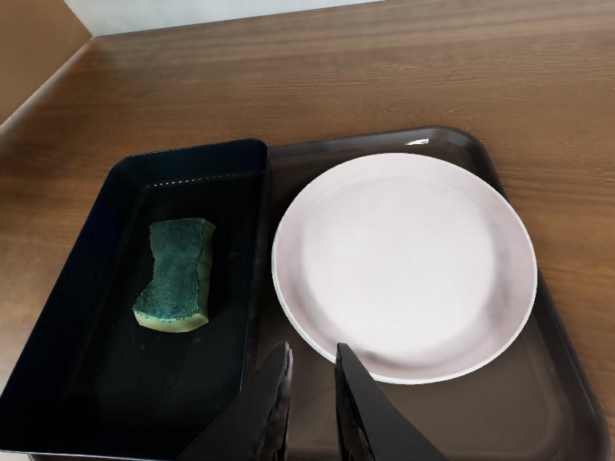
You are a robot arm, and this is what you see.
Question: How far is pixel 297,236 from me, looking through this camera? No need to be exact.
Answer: Approx. 24 cm

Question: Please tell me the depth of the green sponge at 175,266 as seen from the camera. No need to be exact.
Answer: Approx. 24 cm

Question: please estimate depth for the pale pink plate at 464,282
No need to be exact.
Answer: Approx. 20 cm

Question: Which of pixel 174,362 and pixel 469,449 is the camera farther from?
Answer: Pixel 174,362

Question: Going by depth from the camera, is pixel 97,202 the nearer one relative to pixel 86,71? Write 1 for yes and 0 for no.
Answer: 1

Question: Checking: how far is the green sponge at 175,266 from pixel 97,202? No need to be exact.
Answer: Approx. 12 cm

